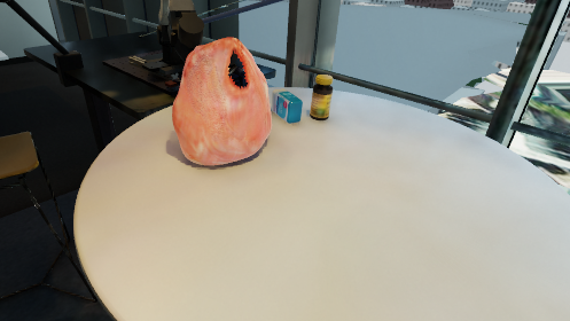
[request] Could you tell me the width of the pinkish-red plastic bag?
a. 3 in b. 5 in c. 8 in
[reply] c. 8 in
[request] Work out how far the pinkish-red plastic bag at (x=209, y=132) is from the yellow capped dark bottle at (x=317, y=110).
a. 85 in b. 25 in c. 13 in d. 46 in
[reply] c. 13 in
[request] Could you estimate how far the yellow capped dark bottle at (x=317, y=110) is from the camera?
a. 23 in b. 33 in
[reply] b. 33 in
